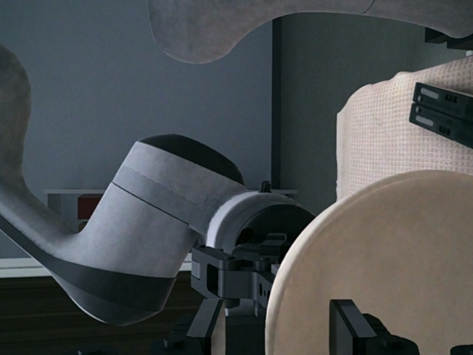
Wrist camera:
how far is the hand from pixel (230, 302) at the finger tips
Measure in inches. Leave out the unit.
3.7
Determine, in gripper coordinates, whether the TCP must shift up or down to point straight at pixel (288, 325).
down
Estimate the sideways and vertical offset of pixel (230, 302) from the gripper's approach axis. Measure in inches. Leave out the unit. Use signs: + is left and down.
(0.8, 0.7)
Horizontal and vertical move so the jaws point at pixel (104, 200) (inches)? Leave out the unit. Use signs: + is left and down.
(5.8, -0.8)
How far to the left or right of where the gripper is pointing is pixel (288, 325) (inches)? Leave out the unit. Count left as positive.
-0.2
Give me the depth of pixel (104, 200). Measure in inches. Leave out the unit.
16.7
